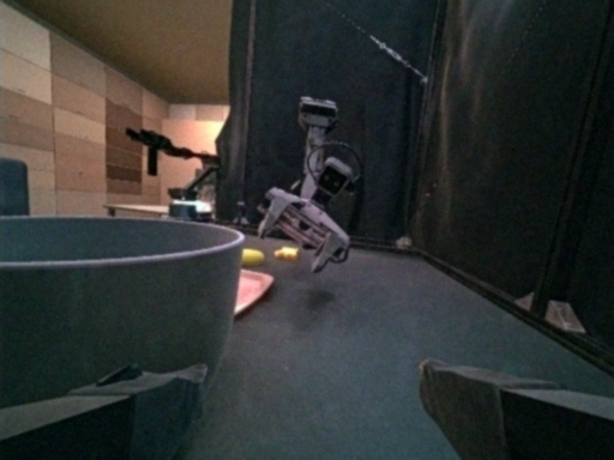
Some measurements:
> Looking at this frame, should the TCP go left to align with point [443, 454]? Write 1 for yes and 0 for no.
0
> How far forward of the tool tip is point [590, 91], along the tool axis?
16.4 centimeters
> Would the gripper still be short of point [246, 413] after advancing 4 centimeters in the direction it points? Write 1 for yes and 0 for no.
1
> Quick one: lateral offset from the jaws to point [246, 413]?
left: 4.0 centimeters
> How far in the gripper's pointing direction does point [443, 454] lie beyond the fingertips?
5.6 centimeters
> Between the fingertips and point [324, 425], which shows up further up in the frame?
the fingertips
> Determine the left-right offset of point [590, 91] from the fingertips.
right: 33.8 centimeters
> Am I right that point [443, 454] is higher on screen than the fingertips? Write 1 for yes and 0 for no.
0
